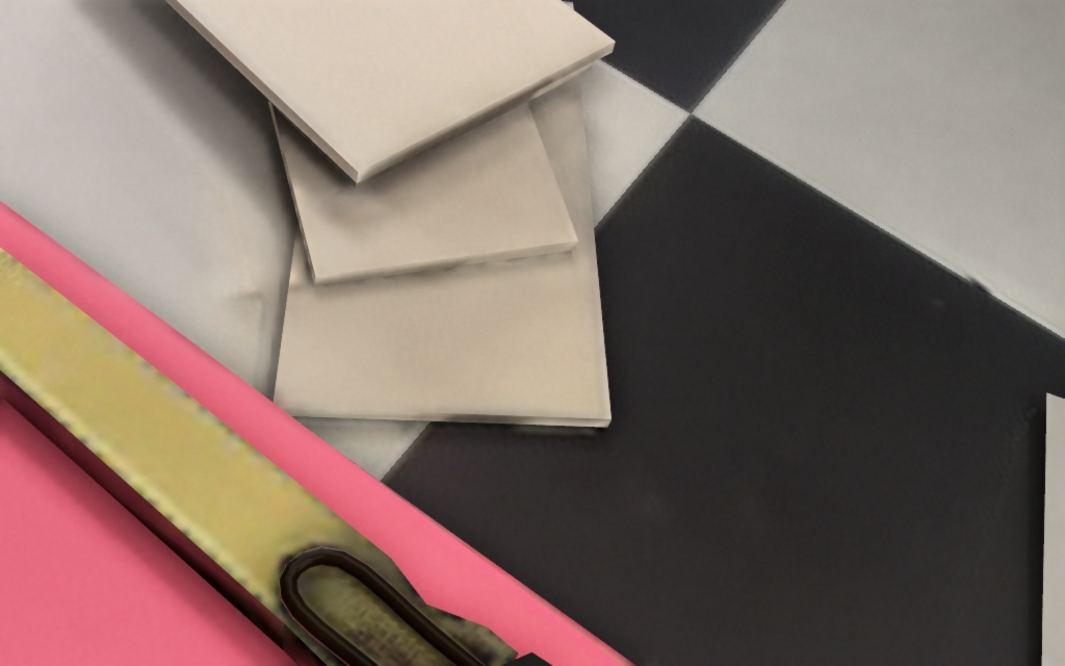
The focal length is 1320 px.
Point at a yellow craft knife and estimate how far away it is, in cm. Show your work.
Position in the image: (132, 436)
Opposite edges: (191, 568), (272, 462)
Apparent size = √((272 − 191)² + (568 − 462)²) = 133 px
Physical size ≈ 2.0 cm
Depth = focal length × physical size ÷ apparent size = 1320 × 2.0 ÷ 133 = 19.8 cm
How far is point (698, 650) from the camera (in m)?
0.229
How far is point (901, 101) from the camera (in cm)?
31.8
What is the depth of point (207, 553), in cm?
19.9
